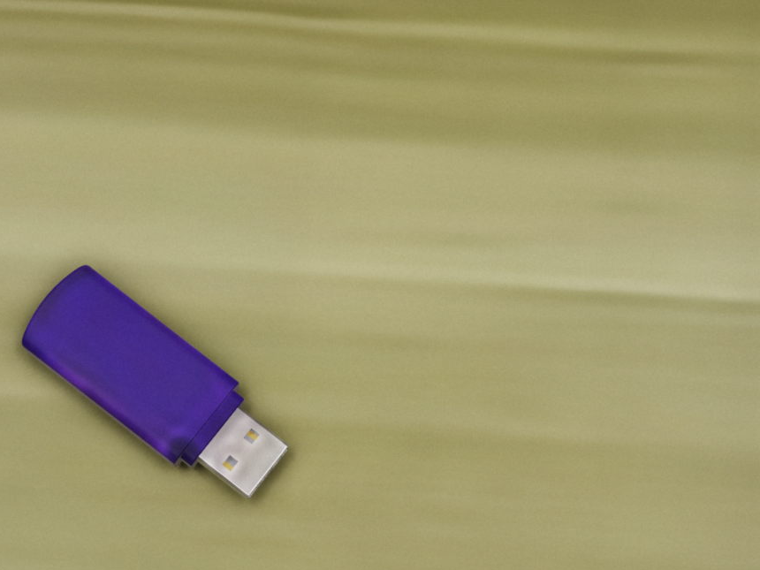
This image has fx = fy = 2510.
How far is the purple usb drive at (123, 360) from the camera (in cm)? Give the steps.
Actual size: about 5.1 cm
Edges: (44, 298), (269, 473)
Apparent size = sqrt((269 - 44)^2 + (473 - 298)^2) = 285 px
Distance = focal length * actual size / apparent size = 2510 * 5.1 / 285 = 44.9 cm
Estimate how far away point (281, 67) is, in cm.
46.3
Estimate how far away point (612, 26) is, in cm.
46.5
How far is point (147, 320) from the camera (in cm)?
44.5
